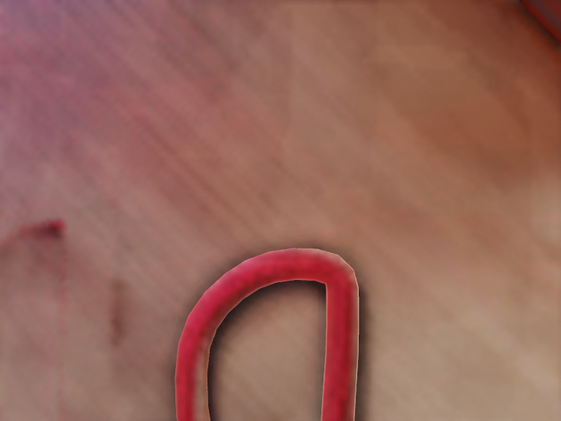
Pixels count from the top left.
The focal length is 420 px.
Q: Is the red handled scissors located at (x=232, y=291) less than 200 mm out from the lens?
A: Yes
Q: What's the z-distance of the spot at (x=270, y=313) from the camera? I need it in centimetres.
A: The depth is 10.9 cm.
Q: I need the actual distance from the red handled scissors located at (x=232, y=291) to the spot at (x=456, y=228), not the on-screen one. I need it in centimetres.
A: 6.0 cm
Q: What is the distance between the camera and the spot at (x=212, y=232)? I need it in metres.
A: About 0.112 m.
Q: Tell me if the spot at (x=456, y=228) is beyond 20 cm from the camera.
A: No
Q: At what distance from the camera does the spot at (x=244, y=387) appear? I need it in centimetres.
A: Its depth is about 10.8 cm.
